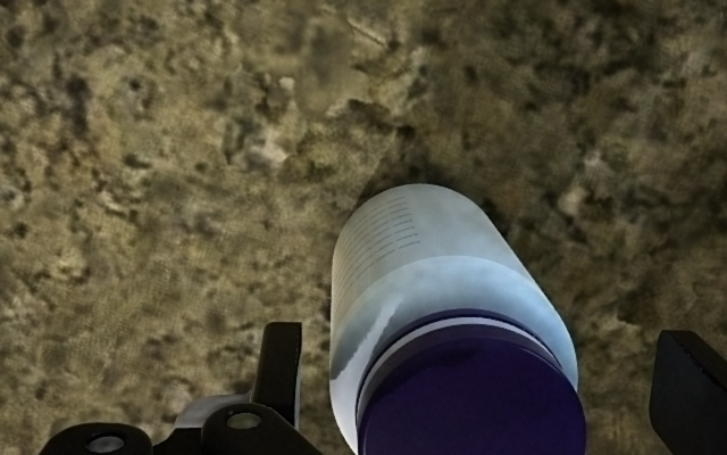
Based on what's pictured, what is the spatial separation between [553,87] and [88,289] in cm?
14.9

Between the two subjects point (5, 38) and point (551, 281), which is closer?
point (5, 38)

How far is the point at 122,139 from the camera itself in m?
0.220

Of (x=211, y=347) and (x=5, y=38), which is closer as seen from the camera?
(x=5, y=38)

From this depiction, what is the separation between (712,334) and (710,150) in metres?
0.059

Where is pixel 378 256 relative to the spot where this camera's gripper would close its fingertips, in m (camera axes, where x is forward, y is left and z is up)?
(0.002, 0.020, 0.021)

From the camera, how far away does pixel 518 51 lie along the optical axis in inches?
8.56

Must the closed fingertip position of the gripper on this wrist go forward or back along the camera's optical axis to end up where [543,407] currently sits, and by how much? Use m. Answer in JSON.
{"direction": "back", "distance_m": 0.037}

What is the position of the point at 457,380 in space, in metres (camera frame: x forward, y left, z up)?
(0.130, -0.016, -0.026)

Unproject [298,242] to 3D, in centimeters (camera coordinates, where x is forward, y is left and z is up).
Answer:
(23.0, 1.9, -0.5)

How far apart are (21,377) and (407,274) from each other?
0.487 feet

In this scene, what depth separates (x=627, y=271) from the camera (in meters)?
0.236

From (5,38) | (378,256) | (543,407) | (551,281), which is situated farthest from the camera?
(551,281)

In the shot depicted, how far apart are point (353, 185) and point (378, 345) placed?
0.284ft

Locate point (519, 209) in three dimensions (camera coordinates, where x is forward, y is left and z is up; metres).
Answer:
(0.229, -0.046, 0.005)

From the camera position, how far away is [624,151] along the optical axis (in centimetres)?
22.6

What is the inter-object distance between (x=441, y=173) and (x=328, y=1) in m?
0.058

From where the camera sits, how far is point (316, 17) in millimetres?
213

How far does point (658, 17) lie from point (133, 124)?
0.150m

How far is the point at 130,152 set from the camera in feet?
0.727

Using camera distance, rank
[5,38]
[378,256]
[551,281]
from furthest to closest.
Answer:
1. [551,281]
2. [5,38]
3. [378,256]

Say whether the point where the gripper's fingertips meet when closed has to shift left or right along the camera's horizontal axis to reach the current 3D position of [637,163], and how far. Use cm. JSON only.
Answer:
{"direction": "right", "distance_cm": 5.7}

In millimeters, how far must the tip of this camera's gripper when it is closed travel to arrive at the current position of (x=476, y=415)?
38

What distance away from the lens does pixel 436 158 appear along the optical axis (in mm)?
225

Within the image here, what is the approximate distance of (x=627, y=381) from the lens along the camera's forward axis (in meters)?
0.245

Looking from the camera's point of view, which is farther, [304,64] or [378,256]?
[304,64]

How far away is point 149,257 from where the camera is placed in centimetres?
23.0
